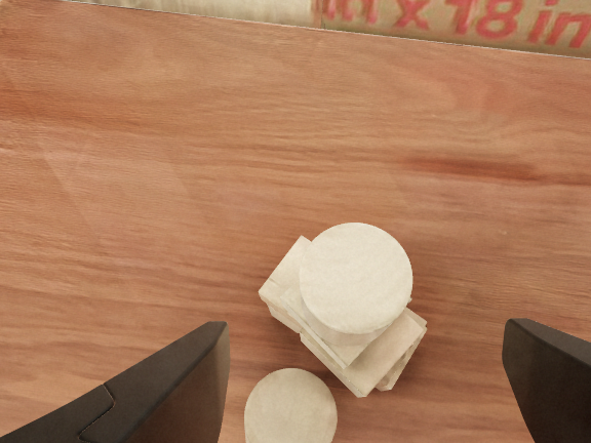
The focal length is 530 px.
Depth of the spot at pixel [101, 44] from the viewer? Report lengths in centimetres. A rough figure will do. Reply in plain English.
Seen from the camera, the spot at pixel [101, 44] lies at a depth of 30 cm.
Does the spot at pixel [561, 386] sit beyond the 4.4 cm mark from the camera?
Yes.
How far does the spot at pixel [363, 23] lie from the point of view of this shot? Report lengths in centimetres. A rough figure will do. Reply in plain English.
The depth of the spot at pixel [363, 23] is 32 cm.
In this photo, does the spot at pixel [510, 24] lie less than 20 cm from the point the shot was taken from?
No.
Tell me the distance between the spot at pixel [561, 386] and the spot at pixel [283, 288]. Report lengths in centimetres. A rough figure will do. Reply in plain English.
Straight-line distance, the spot at pixel [561, 386] to the spot at pixel [283, 288]: 13 cm.
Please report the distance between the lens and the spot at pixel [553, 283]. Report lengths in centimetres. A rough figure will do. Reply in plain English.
In this image, the depth of the spot at pixel [553, 283] is roughly 25 cm.
